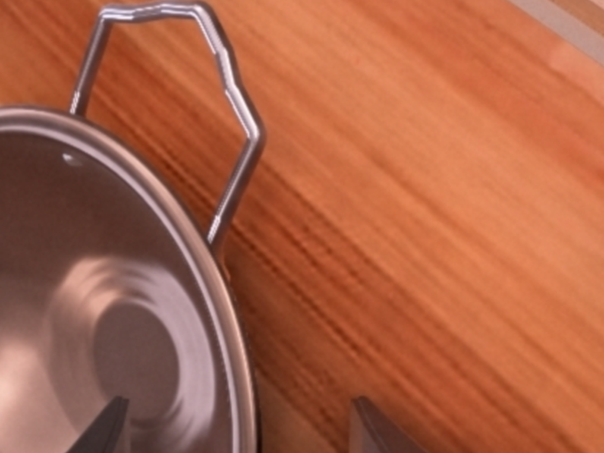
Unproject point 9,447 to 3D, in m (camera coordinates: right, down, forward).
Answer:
(-0.060, 0.046, 0.229)

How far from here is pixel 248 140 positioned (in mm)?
162

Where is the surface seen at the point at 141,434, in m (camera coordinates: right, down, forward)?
(-0.032, 0.041, 0.220)

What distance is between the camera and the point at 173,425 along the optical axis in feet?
0.705

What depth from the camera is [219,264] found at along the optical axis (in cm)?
16.9

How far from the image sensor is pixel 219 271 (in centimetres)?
16.9

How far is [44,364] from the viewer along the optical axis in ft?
0.759

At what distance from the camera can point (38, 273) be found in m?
0.226

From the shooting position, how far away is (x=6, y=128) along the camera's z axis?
192mm

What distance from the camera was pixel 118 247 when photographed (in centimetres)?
21.5

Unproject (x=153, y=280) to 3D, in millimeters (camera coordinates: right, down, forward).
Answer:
(-28, 10, 213)

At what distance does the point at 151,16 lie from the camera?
0.169 meters
